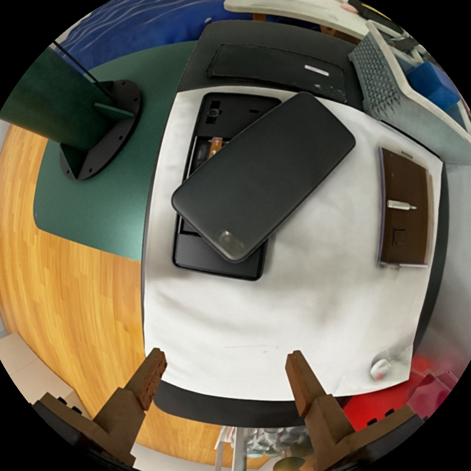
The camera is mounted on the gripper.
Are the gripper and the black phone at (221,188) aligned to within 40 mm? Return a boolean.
False
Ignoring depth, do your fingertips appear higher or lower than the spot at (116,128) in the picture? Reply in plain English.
In the picture, the fingertips appear lower than the spot at (116,128).
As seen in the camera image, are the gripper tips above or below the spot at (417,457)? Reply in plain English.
The gripper tips appear above the spot at (417,457) in the camera image.
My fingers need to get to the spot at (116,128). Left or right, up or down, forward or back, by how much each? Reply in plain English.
The fingertips need to go 217 mm left, 249 mm up and 197 mm forward.
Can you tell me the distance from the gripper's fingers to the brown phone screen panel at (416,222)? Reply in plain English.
254 mm in a straight line.
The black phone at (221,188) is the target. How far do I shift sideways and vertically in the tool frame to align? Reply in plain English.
In gripper coordinates, pointing the fingers straight at the black phone at (221,188) calls for a shift of 6 mm left and 97 mm up.
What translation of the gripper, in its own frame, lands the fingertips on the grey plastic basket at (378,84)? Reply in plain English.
Measured from the fingertips in gripper coordinates, the grey plastic basket at (378,84) lies 175 mm right, 242 mm up and 61 mm forward.
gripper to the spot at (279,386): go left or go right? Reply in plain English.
Should be right.
